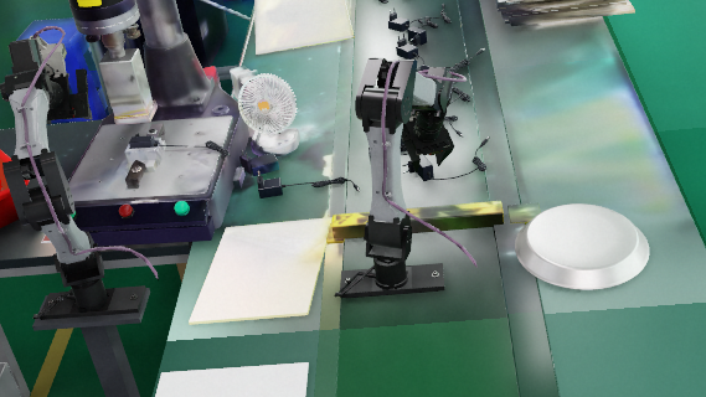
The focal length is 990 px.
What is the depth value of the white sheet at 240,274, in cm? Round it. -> 207
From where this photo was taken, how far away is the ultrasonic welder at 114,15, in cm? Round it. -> 207
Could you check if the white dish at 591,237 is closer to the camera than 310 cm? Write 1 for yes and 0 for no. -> 1
